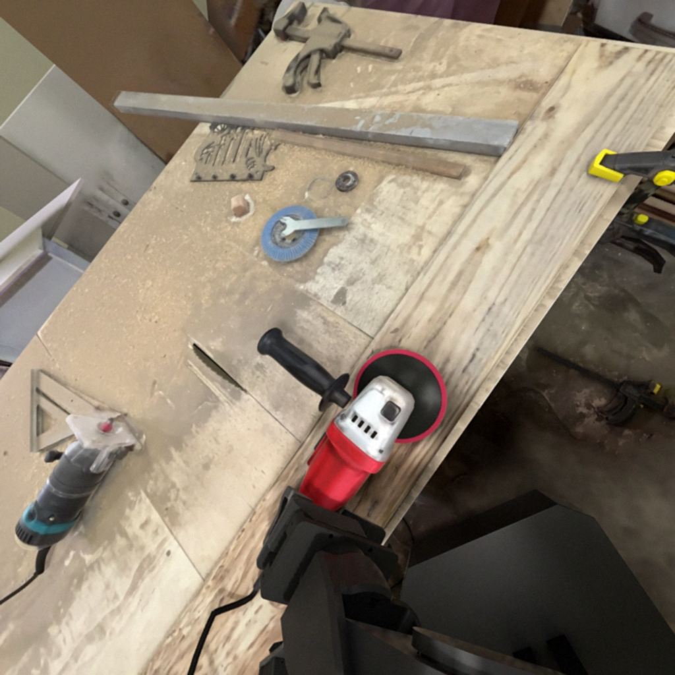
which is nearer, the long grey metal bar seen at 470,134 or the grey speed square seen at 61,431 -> the long grey metal bar
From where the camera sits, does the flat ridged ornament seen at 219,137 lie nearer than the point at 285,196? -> no
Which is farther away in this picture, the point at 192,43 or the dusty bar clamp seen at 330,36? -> the point at 192,43
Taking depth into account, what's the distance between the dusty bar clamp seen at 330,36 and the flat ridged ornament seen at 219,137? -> 296 millimetres
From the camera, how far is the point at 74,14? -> 965 millimetres
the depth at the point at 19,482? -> 576 millimetres
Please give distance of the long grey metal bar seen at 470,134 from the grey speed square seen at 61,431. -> 869 millimetres
